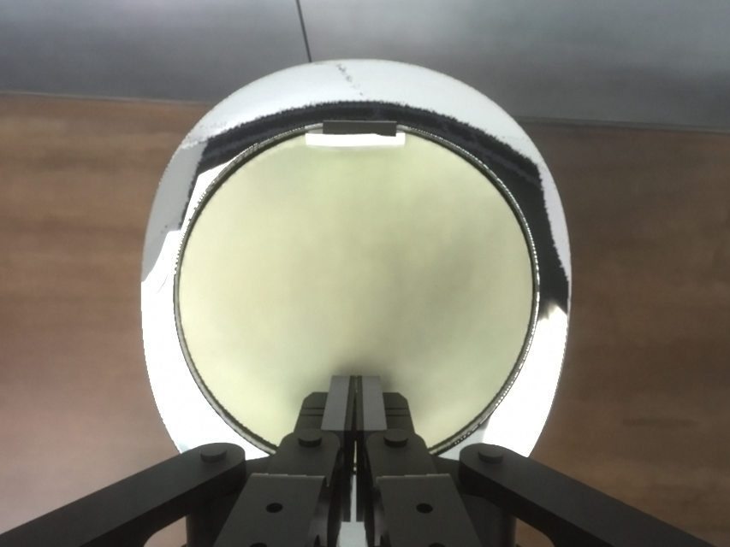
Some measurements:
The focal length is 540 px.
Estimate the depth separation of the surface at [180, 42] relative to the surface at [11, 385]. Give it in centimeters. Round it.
The difference in camera distance, the surface at [180, 42] minus the surface at [11, 385], is 14 cm.
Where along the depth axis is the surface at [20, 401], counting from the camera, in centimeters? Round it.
Looking through the camera, the surface at [20, 401] is about 30 cm away.
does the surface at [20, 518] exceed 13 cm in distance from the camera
yes
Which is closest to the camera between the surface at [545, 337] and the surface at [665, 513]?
When the surface at [545, 337] and the surface at [665, 513] are compared by distance to the camera, the closer is the surface at [545, 337].
